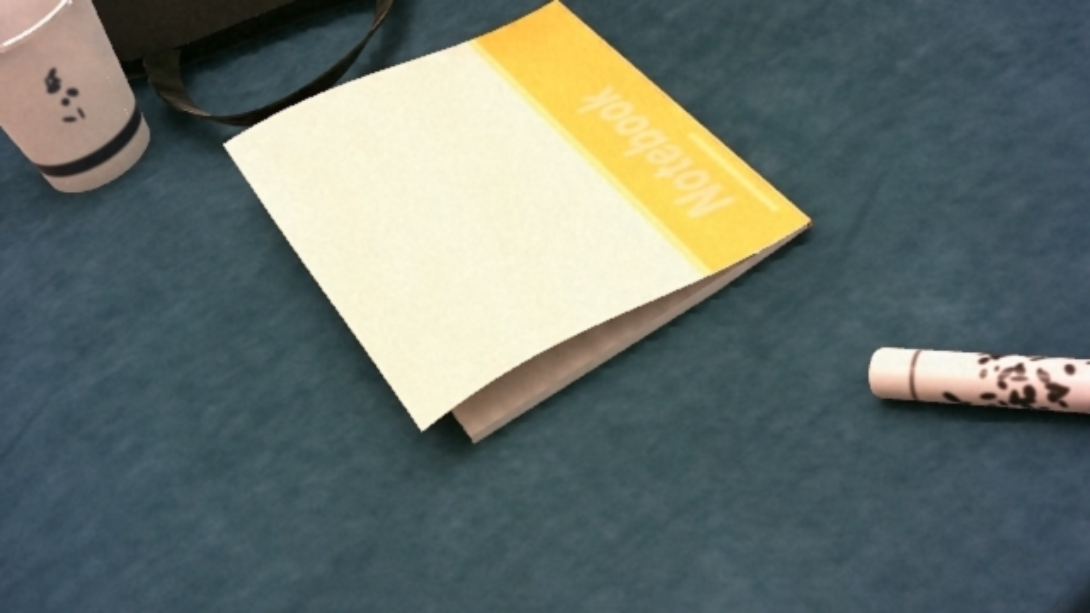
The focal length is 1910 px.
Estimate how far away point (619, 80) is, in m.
0.79
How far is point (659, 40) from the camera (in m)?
0.81
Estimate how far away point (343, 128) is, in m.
0.80
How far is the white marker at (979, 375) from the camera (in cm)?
59.9
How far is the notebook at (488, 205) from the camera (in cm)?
78.9
